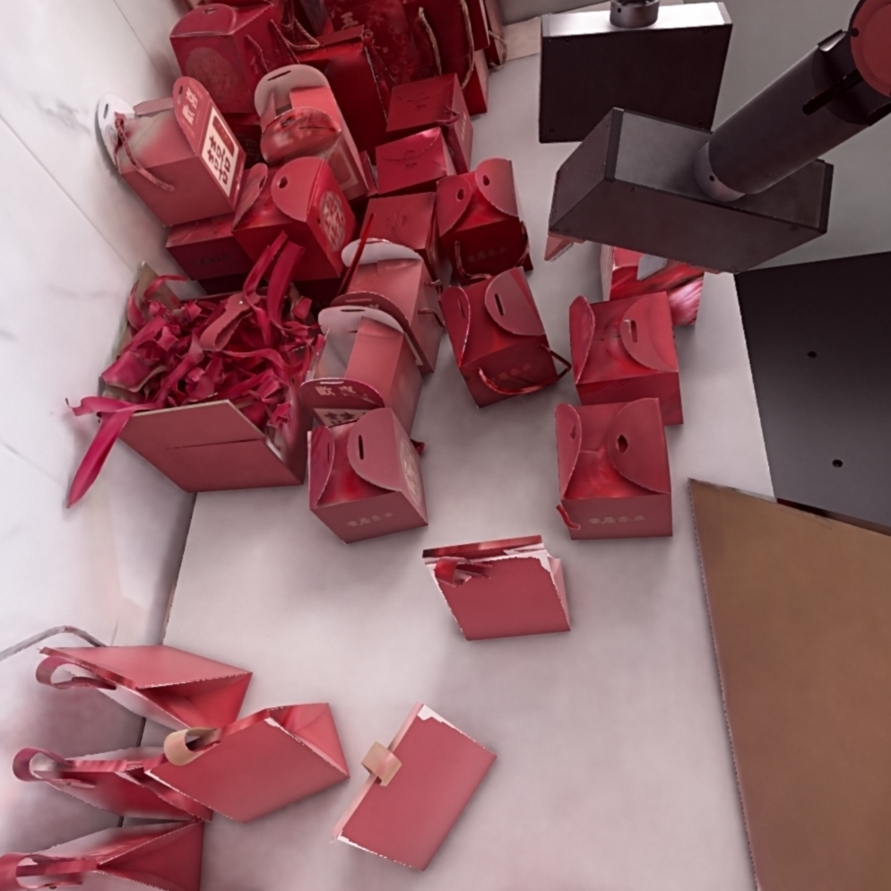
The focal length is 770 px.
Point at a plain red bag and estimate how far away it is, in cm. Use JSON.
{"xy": [144, 680], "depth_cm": 62.9}
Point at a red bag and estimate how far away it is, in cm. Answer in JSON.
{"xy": [429, 750], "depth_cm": 55.6}
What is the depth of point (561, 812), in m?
0.608
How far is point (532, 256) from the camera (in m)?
0.904
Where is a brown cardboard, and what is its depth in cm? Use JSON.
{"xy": [815, 637], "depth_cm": 61.1}
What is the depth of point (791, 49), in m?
1.145
